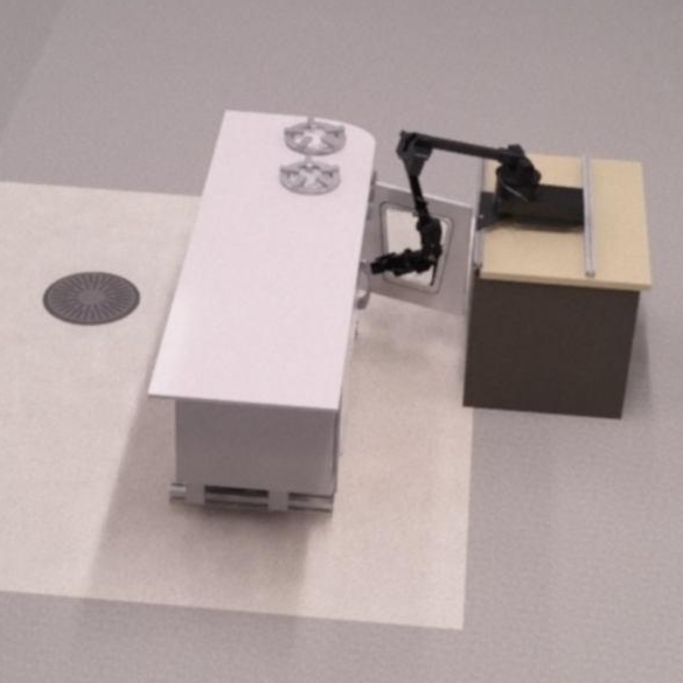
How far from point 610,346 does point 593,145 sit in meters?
1.268

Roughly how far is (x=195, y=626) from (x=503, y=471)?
2.651 ft

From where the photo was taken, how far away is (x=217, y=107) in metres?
5.536

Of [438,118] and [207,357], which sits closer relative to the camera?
[207,357]

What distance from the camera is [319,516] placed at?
4.103m

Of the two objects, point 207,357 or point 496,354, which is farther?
point 496,354

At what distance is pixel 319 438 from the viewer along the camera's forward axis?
154.69 inches

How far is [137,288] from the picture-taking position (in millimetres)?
4771

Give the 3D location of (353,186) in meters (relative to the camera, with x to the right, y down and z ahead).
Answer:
(0.025, -0.331, 4.244)

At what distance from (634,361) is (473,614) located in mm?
973

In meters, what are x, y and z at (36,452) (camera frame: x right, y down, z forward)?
(-0.650, 0.237, 4.243)

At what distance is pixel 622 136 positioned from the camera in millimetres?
5496

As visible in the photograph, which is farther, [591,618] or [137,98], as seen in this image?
[137,98]

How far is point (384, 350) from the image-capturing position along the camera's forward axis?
460.3cm

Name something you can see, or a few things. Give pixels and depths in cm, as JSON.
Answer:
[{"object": "round floor cover", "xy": [81, 301], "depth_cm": 471.3}]

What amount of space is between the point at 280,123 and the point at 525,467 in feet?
3.111

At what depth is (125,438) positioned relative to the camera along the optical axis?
14.090 feet

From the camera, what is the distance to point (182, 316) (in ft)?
12.509
